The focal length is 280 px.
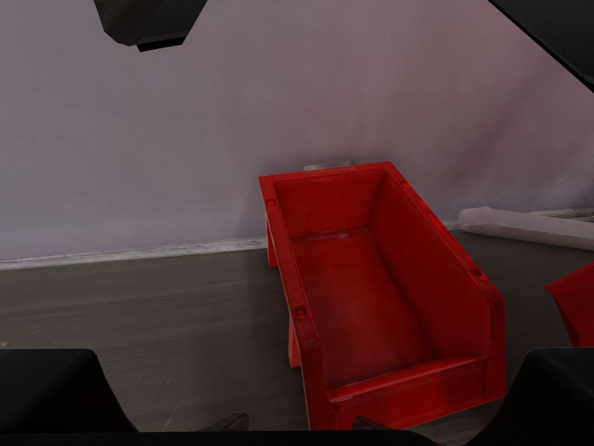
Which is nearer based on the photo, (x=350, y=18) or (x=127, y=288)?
(x=350, y=18)

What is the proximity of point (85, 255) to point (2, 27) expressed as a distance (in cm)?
20.6

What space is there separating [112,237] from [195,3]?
328 millimetres

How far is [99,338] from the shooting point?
209 millimetres

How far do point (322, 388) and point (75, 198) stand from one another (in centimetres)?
25.8

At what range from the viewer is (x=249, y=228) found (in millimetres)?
308

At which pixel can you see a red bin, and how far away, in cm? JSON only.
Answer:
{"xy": [348, 288], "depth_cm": 24.3}

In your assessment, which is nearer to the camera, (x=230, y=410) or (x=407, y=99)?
(x=230, y=410)

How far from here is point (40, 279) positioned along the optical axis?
0.797 feet

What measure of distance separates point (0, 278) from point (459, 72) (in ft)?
1.386

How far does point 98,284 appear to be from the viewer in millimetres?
241

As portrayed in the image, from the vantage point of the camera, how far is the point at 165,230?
291 mm

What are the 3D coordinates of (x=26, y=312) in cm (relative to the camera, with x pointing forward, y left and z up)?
(22.2, 21.7, -7.2)

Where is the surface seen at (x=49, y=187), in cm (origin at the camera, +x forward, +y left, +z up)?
(23.4, 21.0, 3.0)

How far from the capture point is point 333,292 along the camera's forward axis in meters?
0.240

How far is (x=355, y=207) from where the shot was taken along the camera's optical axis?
10.54 inches

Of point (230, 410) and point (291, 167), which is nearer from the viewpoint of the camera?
point (230, 410)

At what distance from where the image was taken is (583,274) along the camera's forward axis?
0.293 ft
